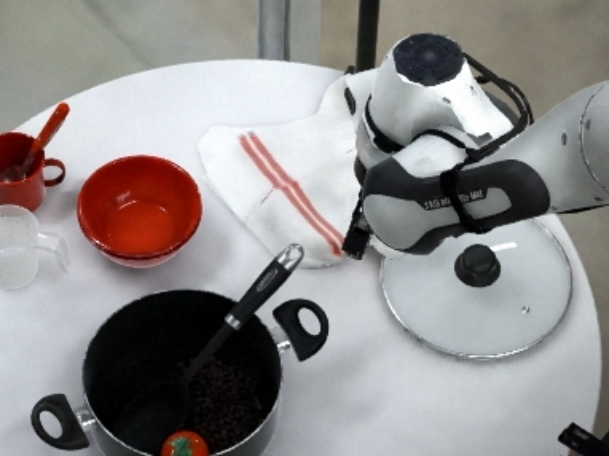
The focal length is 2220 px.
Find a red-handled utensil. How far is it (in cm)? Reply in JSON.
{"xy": [50, 128], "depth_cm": 289.9}
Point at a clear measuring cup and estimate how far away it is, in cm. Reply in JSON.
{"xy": [3, 247], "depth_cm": 292.9}
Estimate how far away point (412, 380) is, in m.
2.792
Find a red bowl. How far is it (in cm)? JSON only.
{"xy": [123, 195], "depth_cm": 295.8}
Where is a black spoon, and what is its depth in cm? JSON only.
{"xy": [136, 420], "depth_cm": 274.7}
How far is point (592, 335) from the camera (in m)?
2.830
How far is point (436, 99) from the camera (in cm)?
216.9
